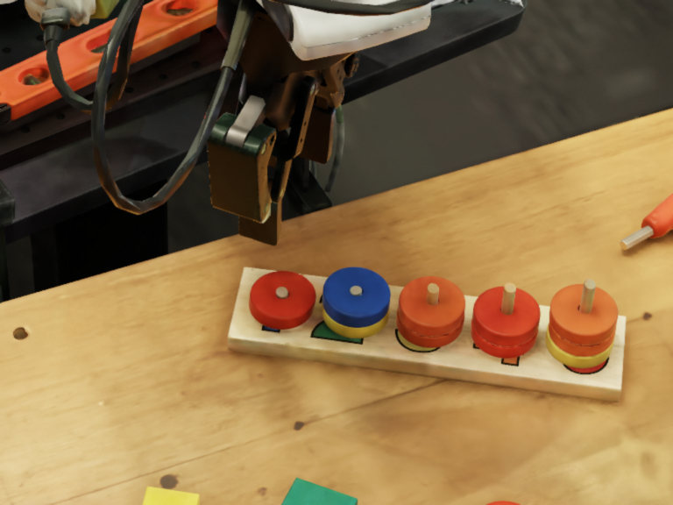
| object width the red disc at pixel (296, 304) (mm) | 36 |
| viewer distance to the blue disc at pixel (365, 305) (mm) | 1171 |
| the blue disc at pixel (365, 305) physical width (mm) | 37 |
